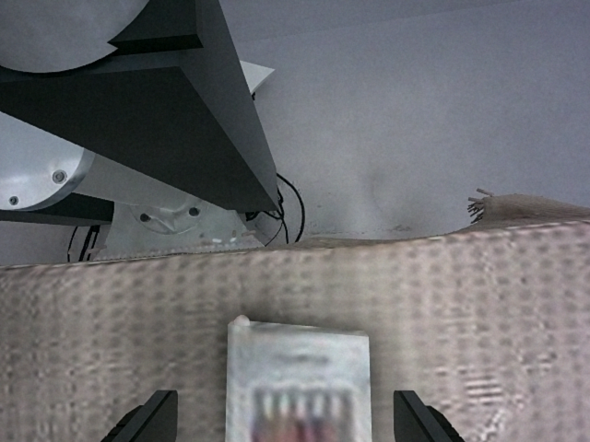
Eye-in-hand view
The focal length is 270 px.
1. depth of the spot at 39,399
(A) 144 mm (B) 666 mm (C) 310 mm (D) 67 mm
A
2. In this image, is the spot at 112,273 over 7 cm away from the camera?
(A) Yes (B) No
A
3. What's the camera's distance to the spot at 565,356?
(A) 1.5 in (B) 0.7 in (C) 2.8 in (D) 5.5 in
D
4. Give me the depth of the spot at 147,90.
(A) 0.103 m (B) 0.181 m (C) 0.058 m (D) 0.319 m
B
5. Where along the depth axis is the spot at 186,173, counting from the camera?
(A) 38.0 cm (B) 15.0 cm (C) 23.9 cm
A
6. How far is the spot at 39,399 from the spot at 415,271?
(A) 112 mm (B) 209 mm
B
